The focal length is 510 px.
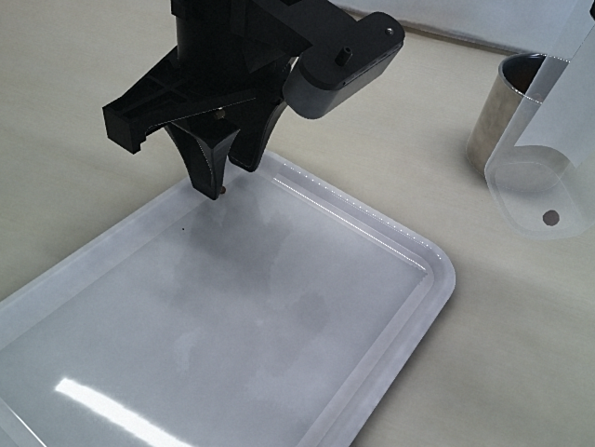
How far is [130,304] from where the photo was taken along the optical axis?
0.978 feet

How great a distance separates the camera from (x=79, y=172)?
37.6 cm

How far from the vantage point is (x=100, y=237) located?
31.9 cm

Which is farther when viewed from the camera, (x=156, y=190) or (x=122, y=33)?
(x=122, y=33)

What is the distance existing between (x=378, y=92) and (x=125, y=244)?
289 millimetres

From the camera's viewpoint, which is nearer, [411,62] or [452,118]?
[452,118]

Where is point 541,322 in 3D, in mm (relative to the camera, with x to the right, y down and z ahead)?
(155, 63, 325)

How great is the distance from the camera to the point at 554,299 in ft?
1.113

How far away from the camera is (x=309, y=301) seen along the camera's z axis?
31.3cm

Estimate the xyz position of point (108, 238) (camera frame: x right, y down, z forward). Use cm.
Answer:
(-12.0, 1.0, 32.0)

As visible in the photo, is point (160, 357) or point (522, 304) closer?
point (160, 357)

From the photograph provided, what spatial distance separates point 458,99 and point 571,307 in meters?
0.242

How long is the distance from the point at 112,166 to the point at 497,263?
11.44 inches

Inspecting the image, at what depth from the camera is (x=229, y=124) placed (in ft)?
0.960

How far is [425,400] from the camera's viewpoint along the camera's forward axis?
28.1 centimetres

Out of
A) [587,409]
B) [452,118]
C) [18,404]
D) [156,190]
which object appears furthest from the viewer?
[452,118]

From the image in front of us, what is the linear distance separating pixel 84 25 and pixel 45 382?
40.2cm

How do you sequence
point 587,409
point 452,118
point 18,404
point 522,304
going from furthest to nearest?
1. point 452,118
2. point 522,304
3. point 587,409
4. point 18,404

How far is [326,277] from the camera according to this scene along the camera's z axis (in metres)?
0.327

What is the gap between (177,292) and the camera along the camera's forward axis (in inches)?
12.09

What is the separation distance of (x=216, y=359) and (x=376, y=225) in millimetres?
146

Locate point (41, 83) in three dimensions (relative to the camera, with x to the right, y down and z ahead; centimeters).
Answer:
(-22.8, -12.5, 44.9)

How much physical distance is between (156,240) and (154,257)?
14 millimetres
